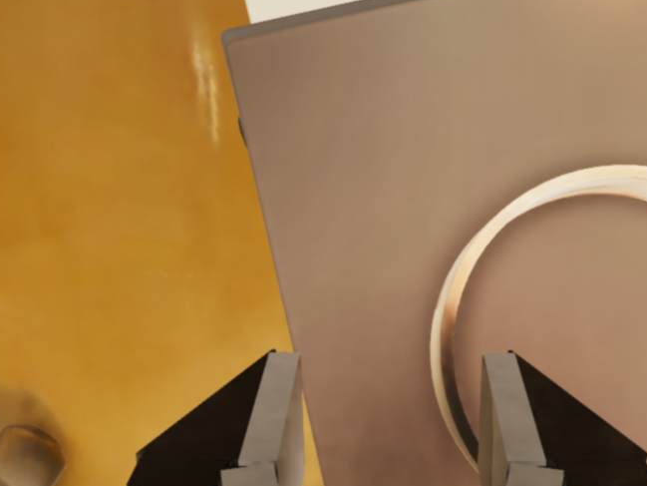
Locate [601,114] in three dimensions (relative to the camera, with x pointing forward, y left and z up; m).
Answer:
(0.252, -0.083, 0.039)

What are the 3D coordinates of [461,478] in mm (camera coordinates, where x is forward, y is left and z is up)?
(243, -39, -66)

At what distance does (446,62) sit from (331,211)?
5.7cm

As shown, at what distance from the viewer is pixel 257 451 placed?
13.8cm

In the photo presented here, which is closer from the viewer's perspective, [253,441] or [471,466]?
[253,441]

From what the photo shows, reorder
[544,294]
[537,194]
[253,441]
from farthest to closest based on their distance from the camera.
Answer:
[544,294] → [537,194] → [253,441]

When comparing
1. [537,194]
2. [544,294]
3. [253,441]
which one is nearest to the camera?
[253,441]

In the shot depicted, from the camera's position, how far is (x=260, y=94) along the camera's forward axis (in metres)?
0.261

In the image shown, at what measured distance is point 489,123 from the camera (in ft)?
0.836

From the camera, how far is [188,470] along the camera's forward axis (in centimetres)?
13.5

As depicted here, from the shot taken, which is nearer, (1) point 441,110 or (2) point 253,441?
(2) point 253,441

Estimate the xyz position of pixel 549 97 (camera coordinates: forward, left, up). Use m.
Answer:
(0.254, -0.068, 0.044)

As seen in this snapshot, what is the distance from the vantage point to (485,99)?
0.840ft

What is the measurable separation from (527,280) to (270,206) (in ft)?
0.258

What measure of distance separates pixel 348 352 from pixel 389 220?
0.040 meters

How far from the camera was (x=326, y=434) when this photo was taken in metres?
0.247

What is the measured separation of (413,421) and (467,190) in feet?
0.226

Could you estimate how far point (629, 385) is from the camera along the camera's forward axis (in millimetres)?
242

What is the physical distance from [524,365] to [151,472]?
7.1cm

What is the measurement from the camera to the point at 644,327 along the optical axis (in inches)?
9.59

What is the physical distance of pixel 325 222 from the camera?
255 mm

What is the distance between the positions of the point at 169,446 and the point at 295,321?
0.369 feet

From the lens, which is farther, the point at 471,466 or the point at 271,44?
the point at 271,44
